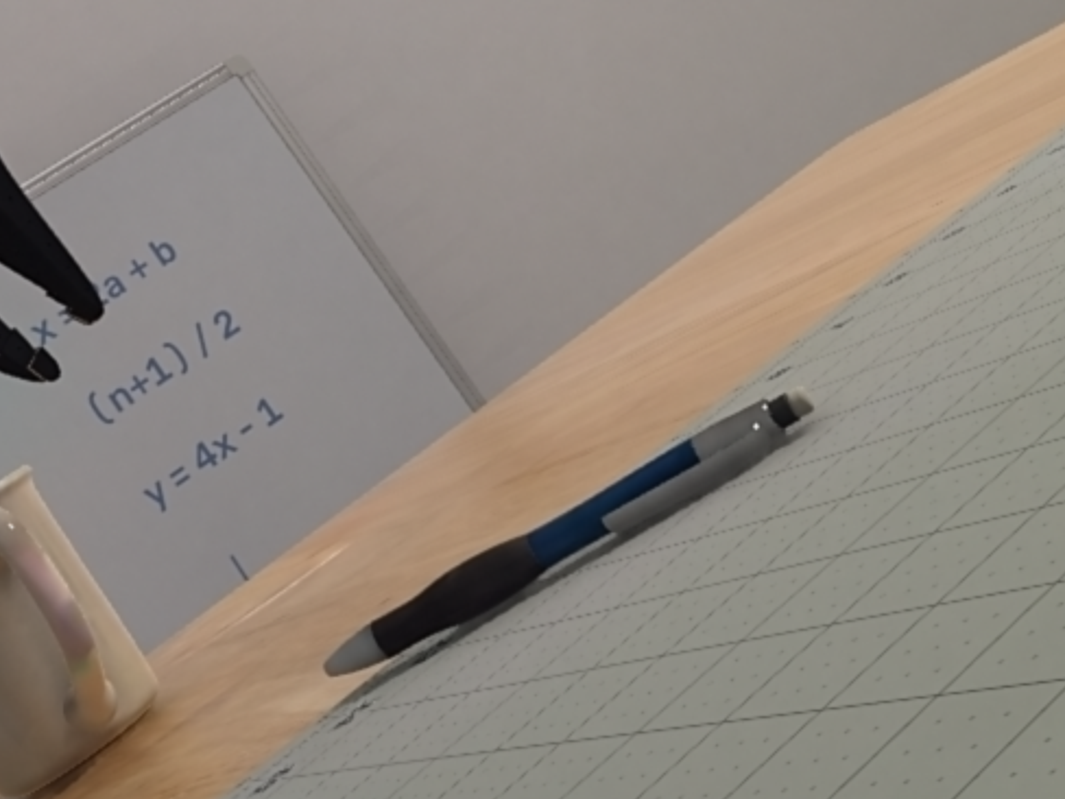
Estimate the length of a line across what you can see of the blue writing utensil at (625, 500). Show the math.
Real size ≈ 13.6 cm
Opposite edges: (325, 672), (809, 395)
Size in pixels = √((809 − 325)² + (672 − 395)²) = 558 px
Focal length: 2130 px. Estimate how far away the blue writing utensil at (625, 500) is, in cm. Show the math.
Depth = focal length × real size / size in pixels = 2130 × 13.6 / 558 = 51.9 cm
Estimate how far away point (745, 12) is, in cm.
212.0
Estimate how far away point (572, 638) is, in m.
0.428
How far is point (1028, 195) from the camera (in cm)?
57.7
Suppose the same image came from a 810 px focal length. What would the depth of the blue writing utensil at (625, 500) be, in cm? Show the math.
Depth = focal length × real size / size in pixels = 810 × 13.6 / 558 = 19.7 cm
